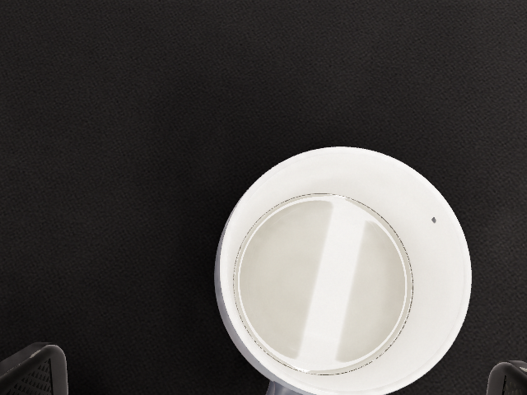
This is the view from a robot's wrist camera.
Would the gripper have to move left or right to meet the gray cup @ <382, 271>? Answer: right
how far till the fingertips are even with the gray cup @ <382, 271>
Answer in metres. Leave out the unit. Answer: 0.111
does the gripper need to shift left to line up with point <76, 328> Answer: yes
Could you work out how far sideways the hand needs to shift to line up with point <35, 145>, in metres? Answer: left: 0.126
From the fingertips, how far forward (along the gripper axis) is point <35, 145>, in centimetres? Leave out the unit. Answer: 15.1
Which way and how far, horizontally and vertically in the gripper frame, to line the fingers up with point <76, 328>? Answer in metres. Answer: left: 0.096, down: 0.045
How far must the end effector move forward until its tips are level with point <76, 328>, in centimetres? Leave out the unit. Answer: 11.0
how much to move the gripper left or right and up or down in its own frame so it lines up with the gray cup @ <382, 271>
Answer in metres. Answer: right: 0.049, down: 0.015
